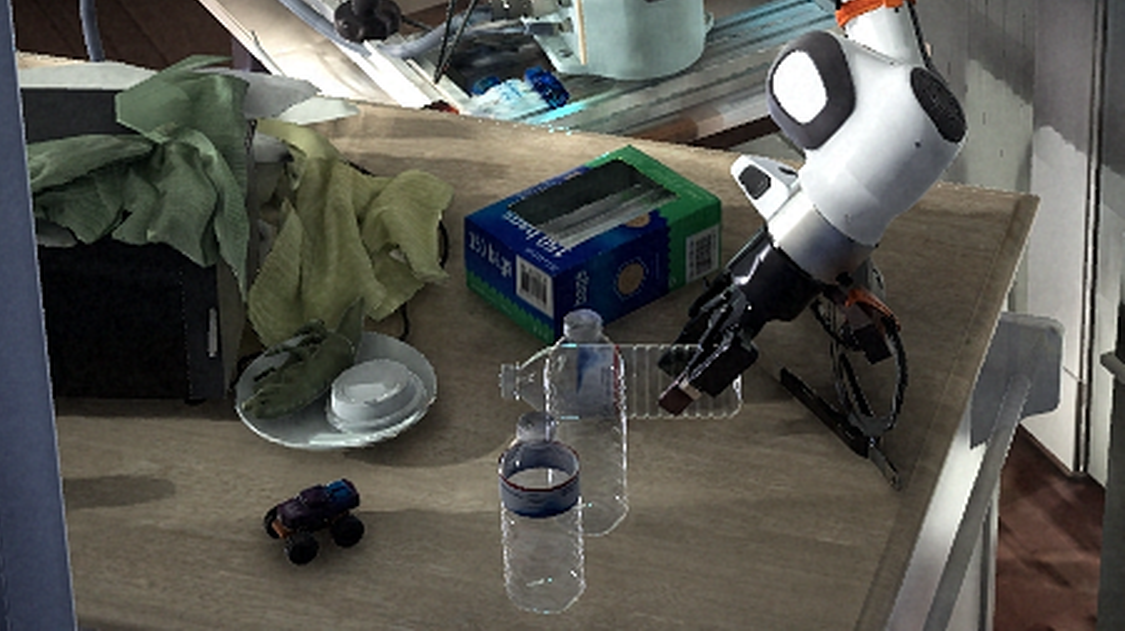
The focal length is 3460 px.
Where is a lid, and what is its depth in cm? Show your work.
Pixel: (372, 385)
Opposite edges: (326, 412), (421, 380)
Span in the image = √((421 − 326)² + (412 − 380)²) = 100 px
True span ≈ 8.5 cm
Distance = focal length × true span ÷ span in the image = 3460 × 8.5 ÷ 100 = 294.1 cm
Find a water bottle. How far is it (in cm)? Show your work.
Pixel: (527, 470)
Opposite edges: (501, 524), (580, 521)
Span in the image = √((580 − 501)² + (524 − 521)²) = 79 px
True span ≈ 6.2 cm
Distance = focal length × true span ÷ span in the image = 3460 × 6.2 ÷ 79 = 271.5 cm
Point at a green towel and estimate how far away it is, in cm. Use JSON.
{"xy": [190, 155], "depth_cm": 292.0}
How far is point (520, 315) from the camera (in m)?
3.06
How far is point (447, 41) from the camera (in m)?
3.60
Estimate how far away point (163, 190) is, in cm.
288.3
